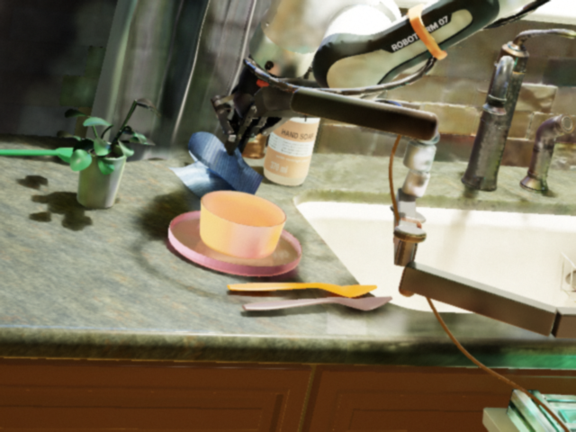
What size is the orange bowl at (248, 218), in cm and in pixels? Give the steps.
Actual size ≈ 10.9 cm
Edge pixels: (200, 217), (280, 233)
Size in the image = √((280 - 200)² + (233 - 217)²) = 82 px
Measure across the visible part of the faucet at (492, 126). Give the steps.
Actual size ≈ 4.9 cm
Edge pixels: (478, 123), (509, 131)
Size in the image = √((509 - 478)² + (131 - 123)²) = 32 px
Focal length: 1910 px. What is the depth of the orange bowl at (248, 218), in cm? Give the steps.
Depth = focal length × actual size / size in the image = 1910 × 10.9 / 82 = 253.9 cm
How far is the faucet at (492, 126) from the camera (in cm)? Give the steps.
Depth = focal length × actual size / size in the image = 1910 × 4.9 / 32 = 292.5 cm
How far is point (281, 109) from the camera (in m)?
2.557
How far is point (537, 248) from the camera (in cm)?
302.3
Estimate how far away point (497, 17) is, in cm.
243.9
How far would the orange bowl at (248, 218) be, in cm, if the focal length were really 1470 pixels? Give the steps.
Depth = focal length × actual size / size in the image = 1470 × 10.9 / 82 = 195.4 cm
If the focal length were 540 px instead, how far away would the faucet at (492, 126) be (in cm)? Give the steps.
Depth = focal length × actual size / size in the image = 540 × 4.9 / 32 = 82.7 cm
